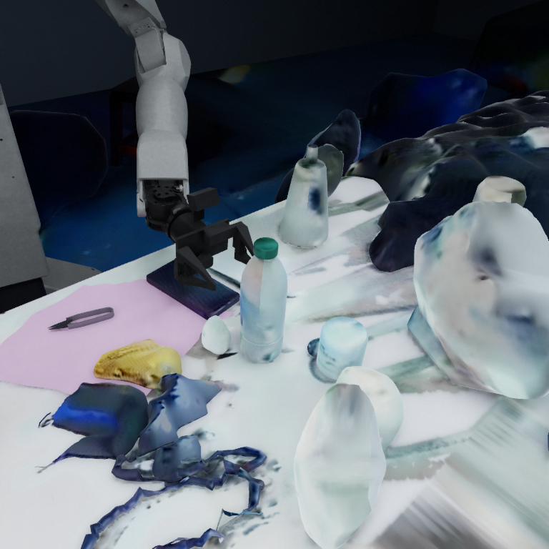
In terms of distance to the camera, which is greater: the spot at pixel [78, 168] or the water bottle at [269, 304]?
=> The spot at pixel [78, 168]
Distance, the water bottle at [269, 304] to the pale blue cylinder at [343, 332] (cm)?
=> 12.1 centimetres
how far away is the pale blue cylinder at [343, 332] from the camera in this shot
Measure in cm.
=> 70.3 centimetres
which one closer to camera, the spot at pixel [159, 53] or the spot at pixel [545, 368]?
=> The spot at pixel [545, 368]
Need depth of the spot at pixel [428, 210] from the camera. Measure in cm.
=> 99.8 centimetres
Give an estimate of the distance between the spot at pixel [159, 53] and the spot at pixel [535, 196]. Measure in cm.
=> 88.0 centimetres
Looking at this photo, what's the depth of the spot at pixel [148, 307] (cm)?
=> 83.5 centimetres
